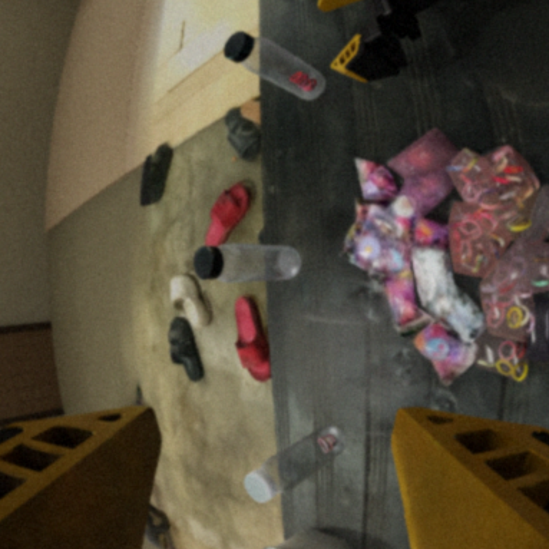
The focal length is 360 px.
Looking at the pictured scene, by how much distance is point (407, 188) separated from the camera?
353 mm

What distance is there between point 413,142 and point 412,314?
18.7 centimetres

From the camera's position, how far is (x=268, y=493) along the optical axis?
1.048 feet

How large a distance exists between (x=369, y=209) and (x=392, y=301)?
104mm

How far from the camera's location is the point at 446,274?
322mm

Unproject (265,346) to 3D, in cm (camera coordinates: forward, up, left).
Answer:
(107.1, -21.7, 2.7)

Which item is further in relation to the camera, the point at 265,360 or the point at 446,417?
the point at 265,360

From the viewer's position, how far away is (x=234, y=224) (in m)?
1.150

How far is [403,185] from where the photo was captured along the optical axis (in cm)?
36.1

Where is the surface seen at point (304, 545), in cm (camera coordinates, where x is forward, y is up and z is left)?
(41.6, -39.6, -3.8)

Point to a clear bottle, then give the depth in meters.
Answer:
(313,85), 0.418 meters

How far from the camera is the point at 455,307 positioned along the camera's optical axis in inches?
12.50

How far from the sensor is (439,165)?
32.8 cm

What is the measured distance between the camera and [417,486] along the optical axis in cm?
6.5

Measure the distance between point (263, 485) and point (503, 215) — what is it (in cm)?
35.5

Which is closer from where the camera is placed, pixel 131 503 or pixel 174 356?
pixel 131 503

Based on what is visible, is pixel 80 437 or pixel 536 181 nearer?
pixel 80 437

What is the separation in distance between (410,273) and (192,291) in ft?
3.370
